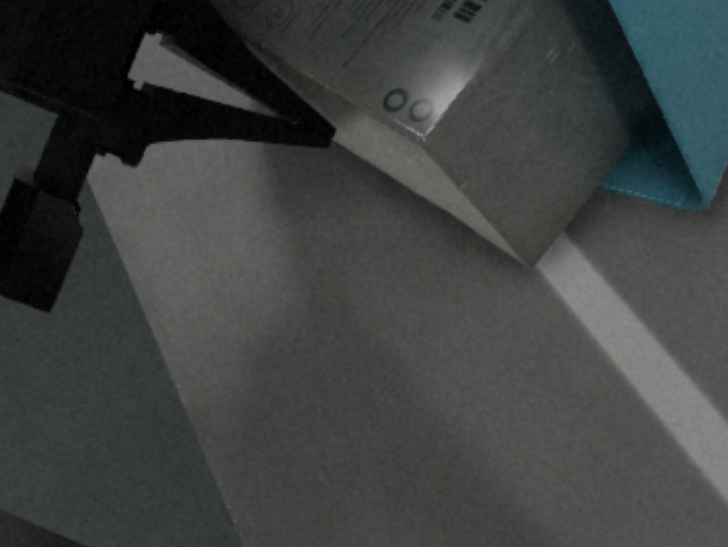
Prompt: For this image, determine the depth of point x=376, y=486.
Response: I'd estimate 40.2 cm.

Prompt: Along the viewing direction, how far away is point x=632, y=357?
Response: The depth is 37.5 cm.

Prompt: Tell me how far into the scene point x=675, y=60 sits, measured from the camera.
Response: 33.6 cm.

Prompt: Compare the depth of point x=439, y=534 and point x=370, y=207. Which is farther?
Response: Point x=370, y=207, by depth.

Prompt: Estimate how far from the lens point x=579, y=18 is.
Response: Around 36.2 cm.

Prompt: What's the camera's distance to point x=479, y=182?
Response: 36.9 cm from the camera.

